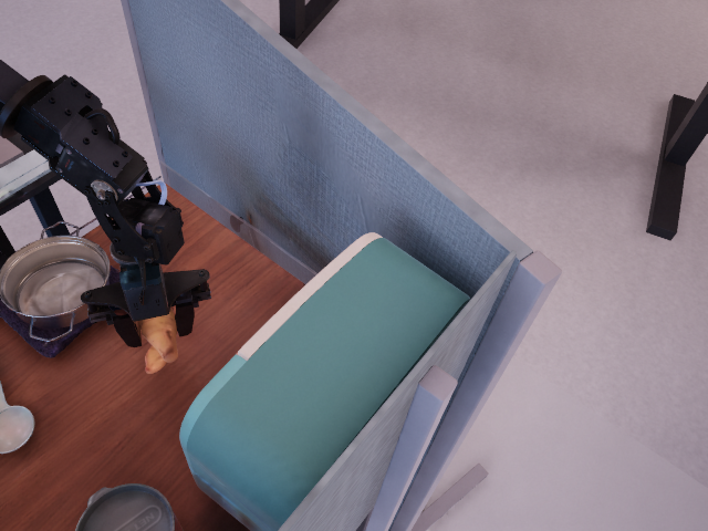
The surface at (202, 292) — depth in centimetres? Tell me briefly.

52.9 cm or so.

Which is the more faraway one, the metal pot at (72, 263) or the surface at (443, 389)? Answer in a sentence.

The metal pot at (72, 263) is deeper.

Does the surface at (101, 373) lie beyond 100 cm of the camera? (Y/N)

N

